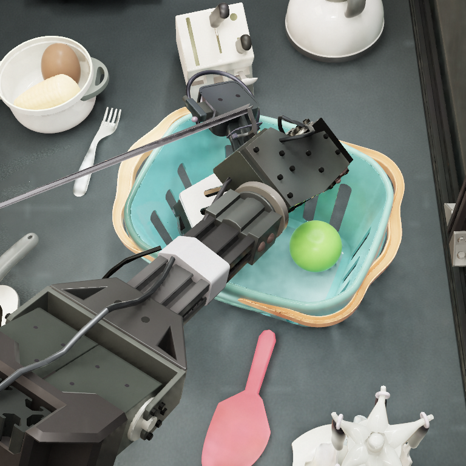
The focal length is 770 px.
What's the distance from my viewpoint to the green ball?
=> approximately 796 millimetres
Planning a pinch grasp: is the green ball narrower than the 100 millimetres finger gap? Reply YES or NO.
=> YES
